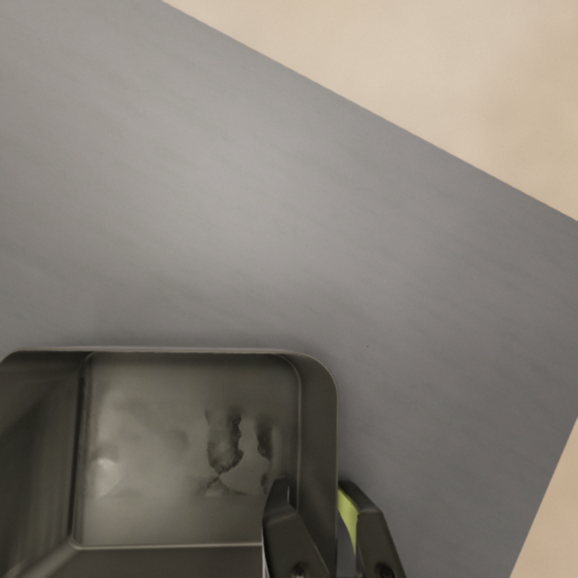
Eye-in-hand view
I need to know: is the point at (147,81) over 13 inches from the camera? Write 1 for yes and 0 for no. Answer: 0
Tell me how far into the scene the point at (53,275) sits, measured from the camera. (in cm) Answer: 14.2
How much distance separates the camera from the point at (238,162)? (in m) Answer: 0.149
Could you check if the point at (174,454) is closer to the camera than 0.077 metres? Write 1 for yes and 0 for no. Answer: 0
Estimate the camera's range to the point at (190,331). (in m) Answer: 0.144
